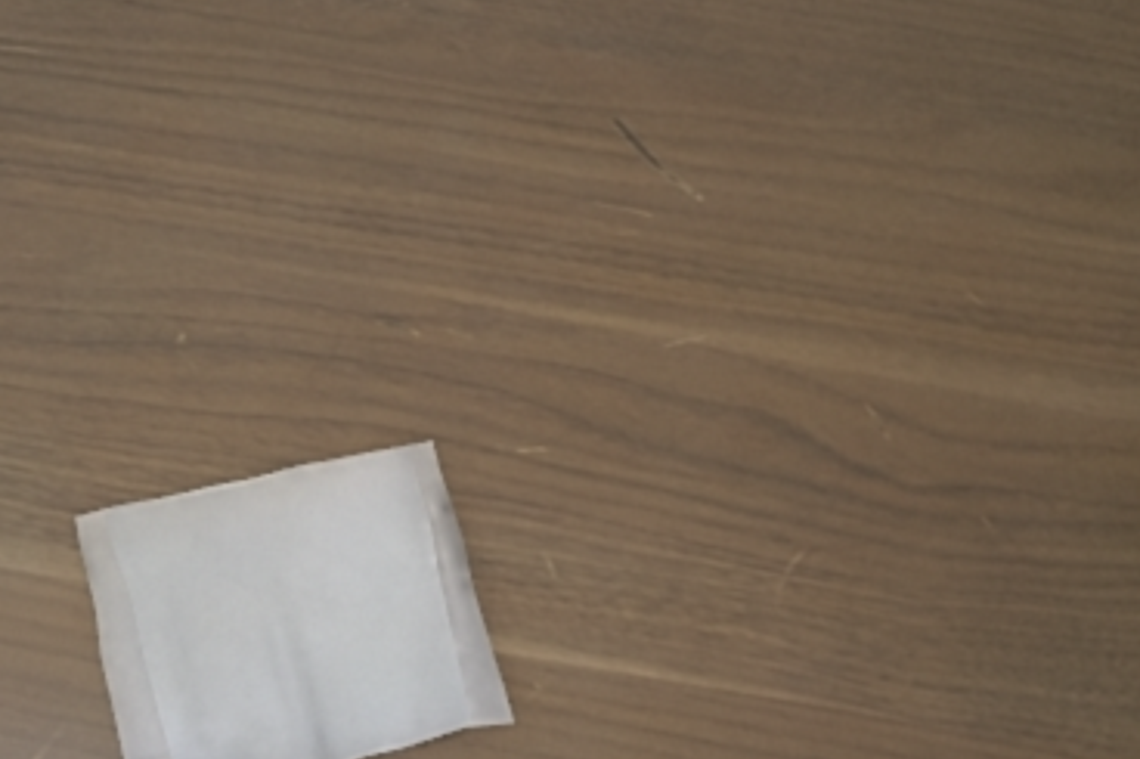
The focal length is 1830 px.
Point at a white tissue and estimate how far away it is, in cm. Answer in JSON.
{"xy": [323, 593], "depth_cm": 52.2}
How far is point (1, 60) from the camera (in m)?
0.563
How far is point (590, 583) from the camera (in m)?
0.533
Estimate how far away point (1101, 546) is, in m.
0.548
